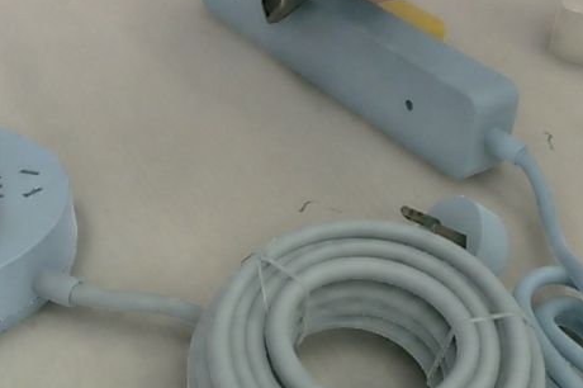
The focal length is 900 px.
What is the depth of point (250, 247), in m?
0.366
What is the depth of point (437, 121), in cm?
40.8
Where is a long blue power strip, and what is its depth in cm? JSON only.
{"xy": [412, 77], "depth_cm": 41.2}
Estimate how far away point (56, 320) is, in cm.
32.5
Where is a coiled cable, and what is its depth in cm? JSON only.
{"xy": [358, 260], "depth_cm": 29.6}
